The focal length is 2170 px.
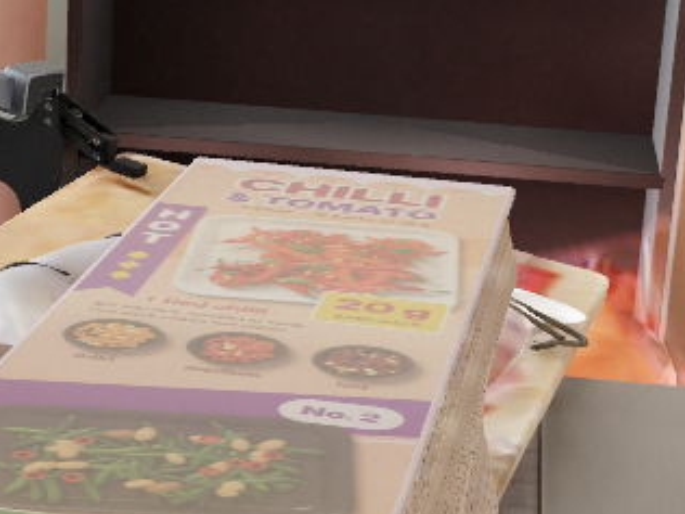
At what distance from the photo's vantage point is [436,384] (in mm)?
630

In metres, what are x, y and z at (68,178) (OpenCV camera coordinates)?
(-0.184, -0.052, 1.454)

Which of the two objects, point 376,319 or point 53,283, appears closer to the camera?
point 376,319

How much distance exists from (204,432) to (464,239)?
218mm

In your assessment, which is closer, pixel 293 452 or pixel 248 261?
pixel 293 452

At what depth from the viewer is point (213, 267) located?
0.728 metres

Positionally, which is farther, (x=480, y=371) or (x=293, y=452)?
(x=480, y=371)

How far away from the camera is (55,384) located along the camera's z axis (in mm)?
611

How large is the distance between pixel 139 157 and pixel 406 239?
722 mm

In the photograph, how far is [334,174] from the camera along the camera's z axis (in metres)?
0.858

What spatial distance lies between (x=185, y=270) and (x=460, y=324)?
99 millimetres

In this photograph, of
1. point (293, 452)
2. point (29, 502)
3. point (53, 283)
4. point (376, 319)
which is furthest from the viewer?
point (53, 283)

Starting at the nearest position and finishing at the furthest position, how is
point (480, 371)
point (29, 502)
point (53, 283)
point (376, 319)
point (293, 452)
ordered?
1. point (29, 502)
2. point (293, 452)
3. point (376, 319)
4. point (480, 371)
5. point (53, 283)

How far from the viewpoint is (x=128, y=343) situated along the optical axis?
2.129 ft

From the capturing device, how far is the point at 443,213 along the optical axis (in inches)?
31.92

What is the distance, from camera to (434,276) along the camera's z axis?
28.87 inches

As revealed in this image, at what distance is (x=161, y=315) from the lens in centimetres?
67.6

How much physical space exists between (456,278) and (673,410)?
0.636 metres

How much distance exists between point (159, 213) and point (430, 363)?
17.5 centimetres

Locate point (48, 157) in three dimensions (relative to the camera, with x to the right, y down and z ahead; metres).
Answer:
(-0.196, -0.066, 1.442)

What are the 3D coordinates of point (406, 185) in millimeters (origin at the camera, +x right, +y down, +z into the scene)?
(25, -28, 847)

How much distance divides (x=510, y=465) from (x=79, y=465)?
0.556 metres

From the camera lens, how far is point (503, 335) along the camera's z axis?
122.8 cm
